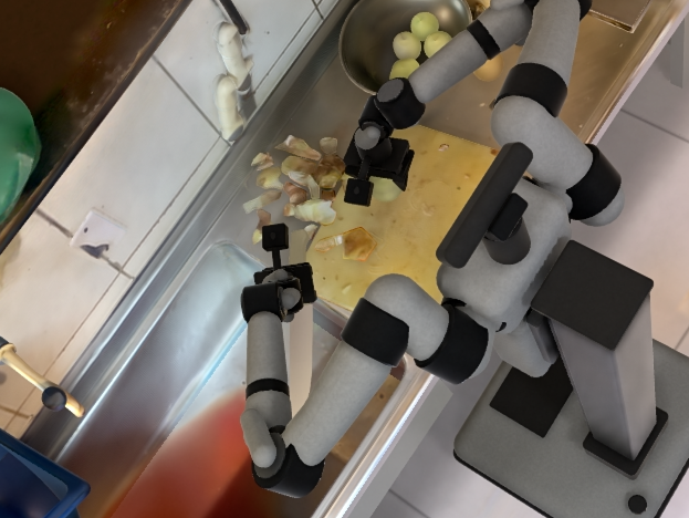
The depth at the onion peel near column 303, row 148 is 1.98 m.
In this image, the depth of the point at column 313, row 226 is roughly 1.93 m.
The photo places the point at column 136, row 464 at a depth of 2.16 m.
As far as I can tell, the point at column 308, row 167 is 1.96 m from the camera.
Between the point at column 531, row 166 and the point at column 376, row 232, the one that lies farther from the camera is the point at column 376, row 232.
